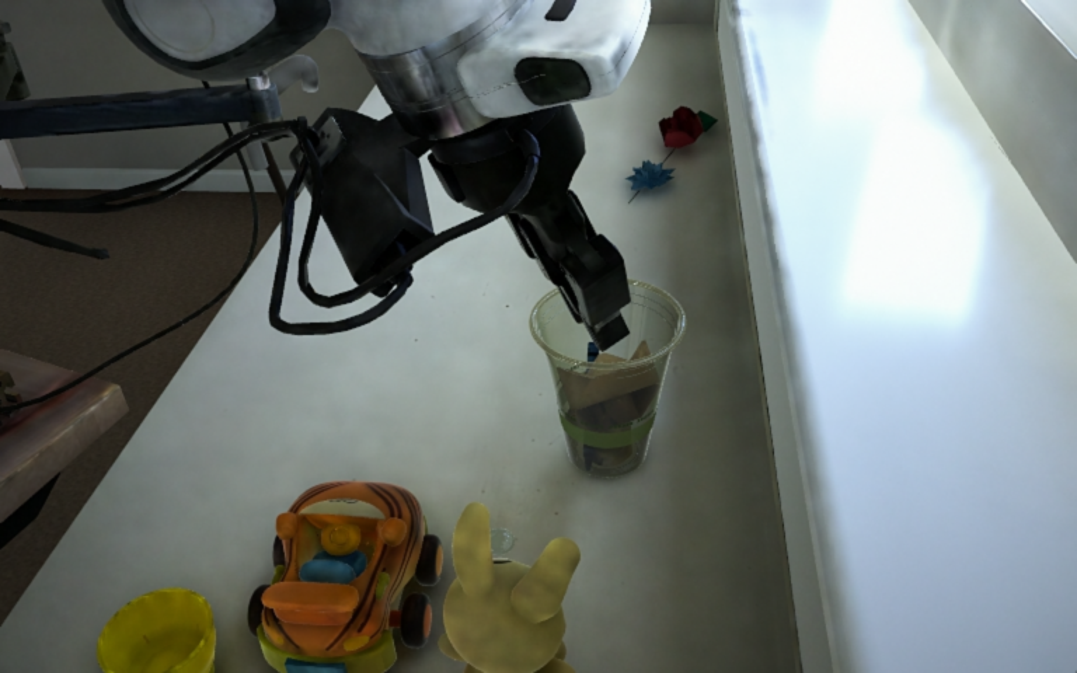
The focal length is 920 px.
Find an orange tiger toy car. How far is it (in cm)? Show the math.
Location: (333, 534)
Opposite edges: (273, 576), (439, 576)
Size in pixels = 439 - 273 = 166 px
Actual size ≈ 9.4 cm
Depth = focal length · actual size / size in pixels = 920 · 9.4 / 166 = 52.1 cm
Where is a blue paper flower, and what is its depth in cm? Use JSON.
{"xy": [656, 177], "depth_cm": 94.4}
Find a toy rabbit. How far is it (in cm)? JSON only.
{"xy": [532, 626], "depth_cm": 41.6}
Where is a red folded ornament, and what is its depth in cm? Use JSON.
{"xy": [690, 126], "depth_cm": 100.6}
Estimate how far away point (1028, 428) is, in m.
0.222
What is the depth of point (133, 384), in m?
2.132
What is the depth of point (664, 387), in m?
0.689
